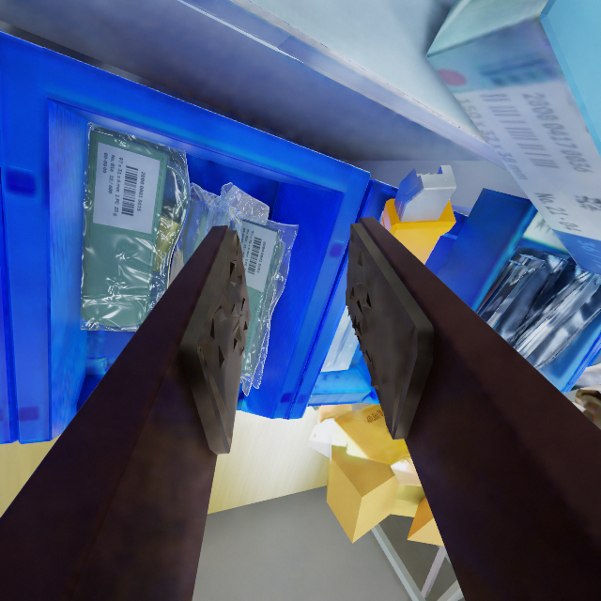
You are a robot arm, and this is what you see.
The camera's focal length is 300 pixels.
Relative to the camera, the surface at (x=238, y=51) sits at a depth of ten inches.
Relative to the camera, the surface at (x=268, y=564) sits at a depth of fifty-eight inches.
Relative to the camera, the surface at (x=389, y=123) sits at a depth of twelve inches.
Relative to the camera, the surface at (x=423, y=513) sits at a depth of forty-two inches.
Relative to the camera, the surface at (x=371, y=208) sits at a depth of five inches.
